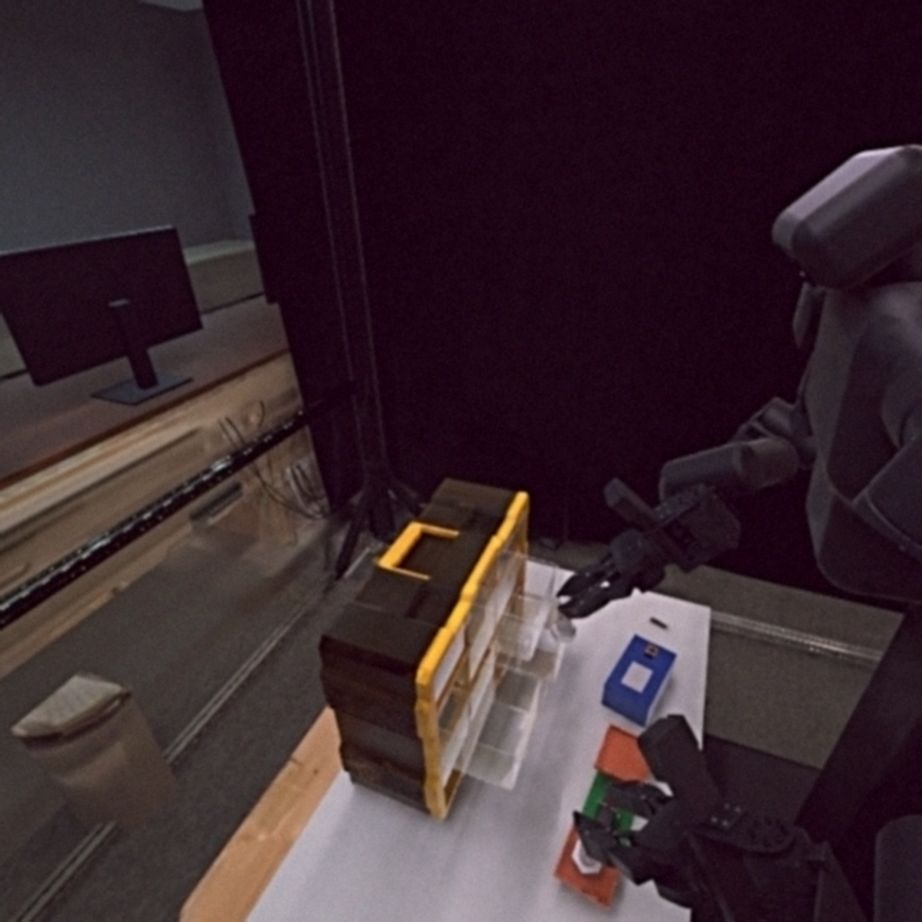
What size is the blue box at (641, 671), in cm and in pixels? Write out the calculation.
Real size ≈ 13.8 cm
Edges: (620, 714), (655, 644)
Size in pixels = √((655 - 620)² + (714 - 644)²) = 78 px
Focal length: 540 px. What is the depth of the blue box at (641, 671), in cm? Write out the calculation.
Depth = focal length · real size / size in pixels = 540 · 13.8 / 78 = 95.5 cm
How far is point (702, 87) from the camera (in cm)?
138.5
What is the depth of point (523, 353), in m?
1.892
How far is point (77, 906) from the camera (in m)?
1.203
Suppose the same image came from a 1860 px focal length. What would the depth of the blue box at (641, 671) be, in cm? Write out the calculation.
Depth = focal length · real size / size in pixels = 1860 · 13.8 / 78 = 329.1 cm
